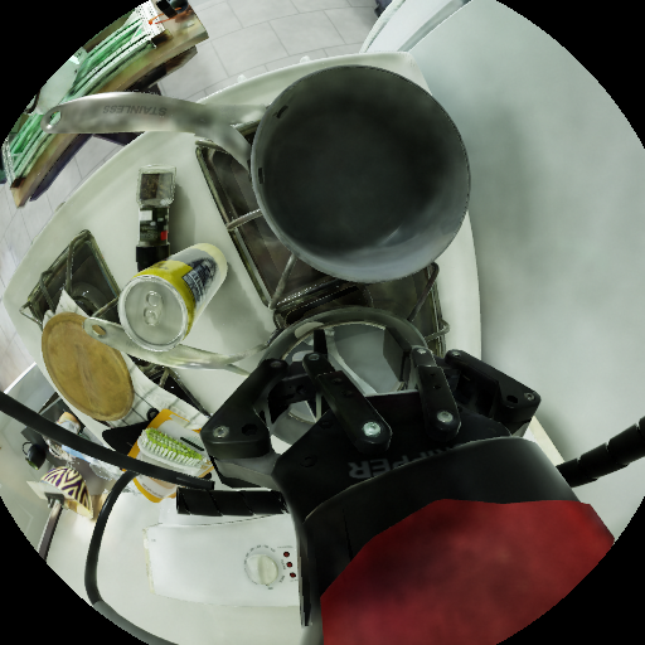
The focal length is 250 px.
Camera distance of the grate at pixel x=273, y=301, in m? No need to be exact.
0.26 m
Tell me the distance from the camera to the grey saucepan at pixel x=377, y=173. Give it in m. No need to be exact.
0.22 m
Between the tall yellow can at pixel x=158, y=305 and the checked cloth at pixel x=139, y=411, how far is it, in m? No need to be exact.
0.26 m
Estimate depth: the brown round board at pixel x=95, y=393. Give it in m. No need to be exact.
0.25 m
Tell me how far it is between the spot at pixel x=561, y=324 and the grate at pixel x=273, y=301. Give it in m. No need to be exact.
0.35 m
